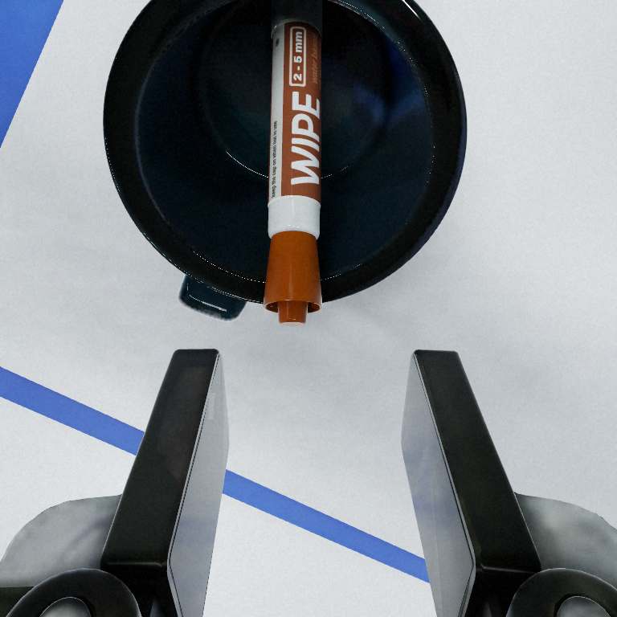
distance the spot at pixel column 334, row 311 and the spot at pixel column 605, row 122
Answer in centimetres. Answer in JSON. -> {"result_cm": 15.5}
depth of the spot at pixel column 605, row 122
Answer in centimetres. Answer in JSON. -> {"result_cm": 24.7}
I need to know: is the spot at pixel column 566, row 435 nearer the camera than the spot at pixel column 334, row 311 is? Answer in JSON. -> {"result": false}
